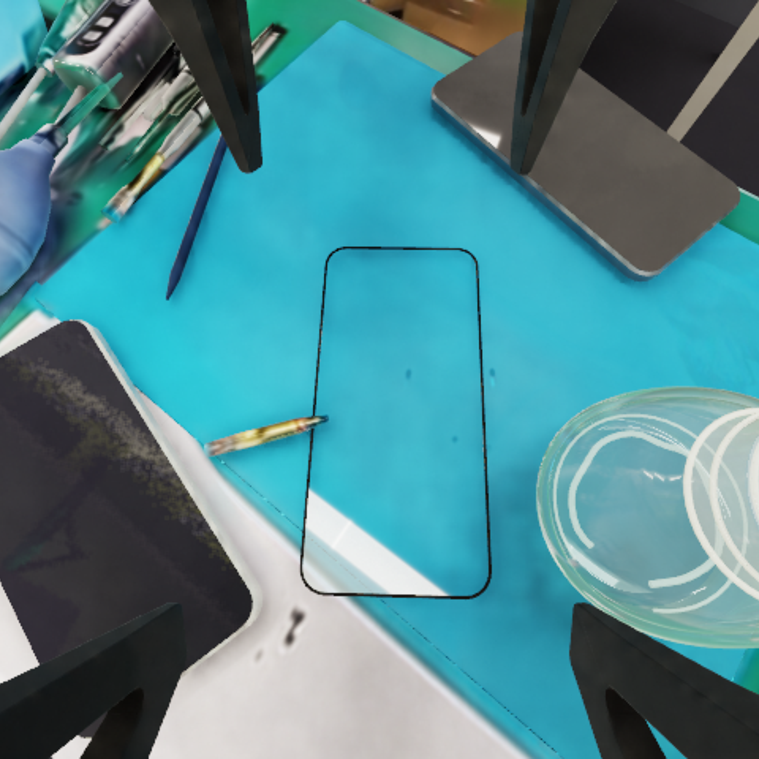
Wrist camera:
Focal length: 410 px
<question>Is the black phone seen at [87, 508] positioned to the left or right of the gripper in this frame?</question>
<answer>left</answer>
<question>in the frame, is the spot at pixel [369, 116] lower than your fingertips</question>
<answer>no</answer>
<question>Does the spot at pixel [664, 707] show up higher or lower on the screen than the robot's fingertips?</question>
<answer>lower</answer>
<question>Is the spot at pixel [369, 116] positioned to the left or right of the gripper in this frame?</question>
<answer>left</answer>
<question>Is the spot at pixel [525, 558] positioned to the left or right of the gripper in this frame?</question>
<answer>right</answer>
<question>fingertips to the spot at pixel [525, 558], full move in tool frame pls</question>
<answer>right by 5.3 cm; down by 2.6 cm; forward by 6.4 cm</answer>
